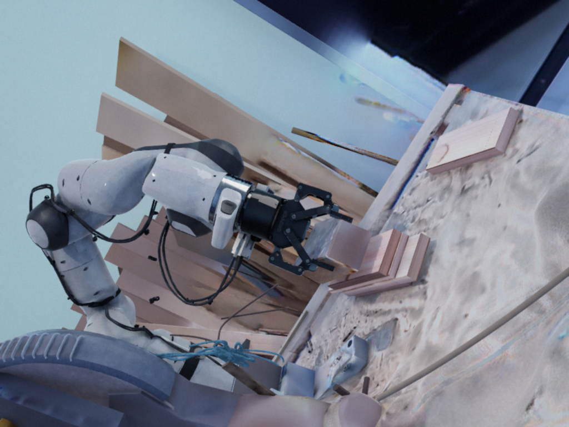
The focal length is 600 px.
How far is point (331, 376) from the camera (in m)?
0.994
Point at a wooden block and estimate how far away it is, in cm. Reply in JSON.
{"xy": [494, 145], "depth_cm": 89.9}
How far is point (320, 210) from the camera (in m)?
0.975
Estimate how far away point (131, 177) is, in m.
1.166
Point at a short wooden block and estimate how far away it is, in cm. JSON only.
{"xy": [474, 138], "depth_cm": 96.7}
